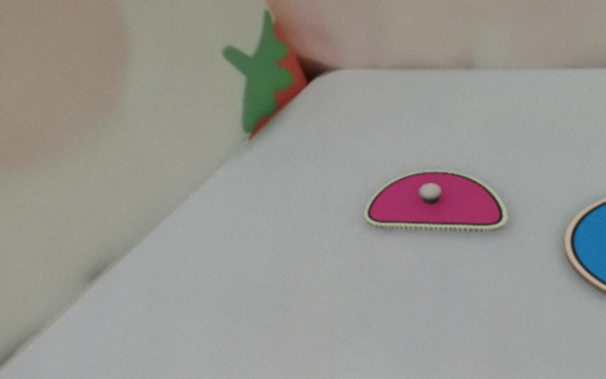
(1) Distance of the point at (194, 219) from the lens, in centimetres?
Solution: 27.4 cm
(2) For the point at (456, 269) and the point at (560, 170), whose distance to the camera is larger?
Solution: The point at (560, 170)
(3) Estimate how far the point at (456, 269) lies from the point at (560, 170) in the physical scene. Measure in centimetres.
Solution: 9.8 cm
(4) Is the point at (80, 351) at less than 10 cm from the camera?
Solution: No
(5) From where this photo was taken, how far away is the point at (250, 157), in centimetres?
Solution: 32.0 cm
